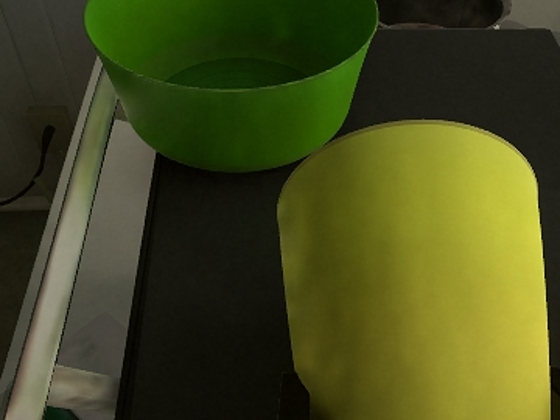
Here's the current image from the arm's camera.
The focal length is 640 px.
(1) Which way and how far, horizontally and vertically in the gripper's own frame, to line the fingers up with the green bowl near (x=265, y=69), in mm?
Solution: Move the gripper 45mm left and 92mm up.
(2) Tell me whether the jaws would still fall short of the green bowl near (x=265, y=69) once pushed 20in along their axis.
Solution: No.
